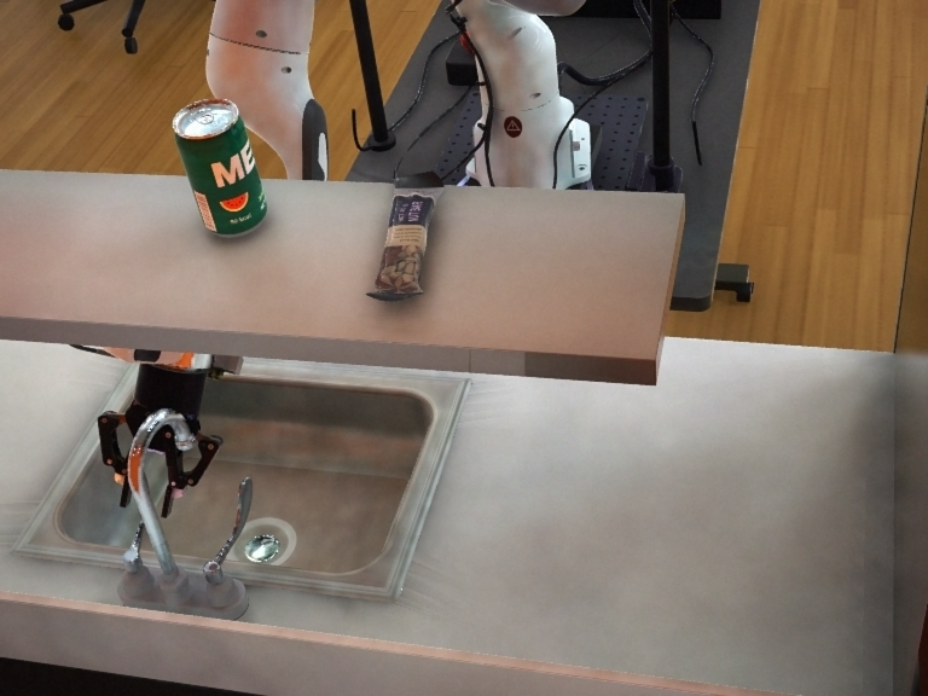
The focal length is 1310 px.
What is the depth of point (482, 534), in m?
1.50
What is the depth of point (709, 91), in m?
2.17
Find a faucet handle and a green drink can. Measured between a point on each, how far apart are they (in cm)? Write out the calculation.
Faucet handle: pixel (245, 499), depth ≈ 145.9 cm
Green drink can: pixel (210, 129), depth ≈ 104.4 cm
Offset across the image ≈ 34.4 cm
Depth offset = 145.9 − 104.4 = 41.5 cm
Distance = √(offset across the image² + depth offset²) = √(34.4² + 41.5²) = 53.9 cm
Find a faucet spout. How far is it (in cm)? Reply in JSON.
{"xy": [151, 423], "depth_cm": 134.5}
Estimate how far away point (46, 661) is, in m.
1.43
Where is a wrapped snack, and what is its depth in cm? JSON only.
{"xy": [392, 285], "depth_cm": 101.0}
